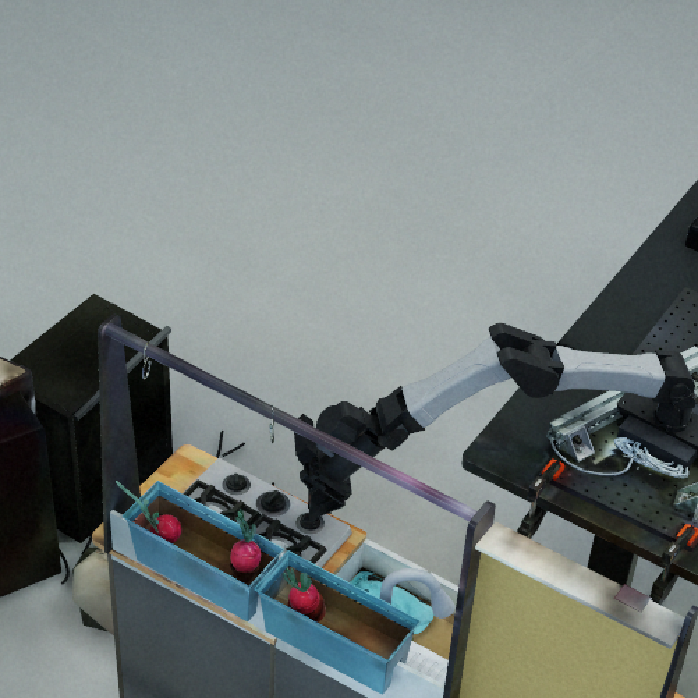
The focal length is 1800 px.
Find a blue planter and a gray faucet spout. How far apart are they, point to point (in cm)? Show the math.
Blue planter: pixel (354, 624), depth: about 296.3 cm
Gray faucet spout: pixel (404, 574), depth: about 290.5 cm
Gap across the image: about 11.9 cm
Depth gap = 296.3 - 290.5 = 5.8 cm
Straight-line distance = sqrt(gap across the image^2 + depth gap^2) = sqrt(11.9^2 + 5.8^2) = 13.2 cm
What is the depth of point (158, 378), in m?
3.864
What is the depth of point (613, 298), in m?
3.513
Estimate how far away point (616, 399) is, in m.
3.255
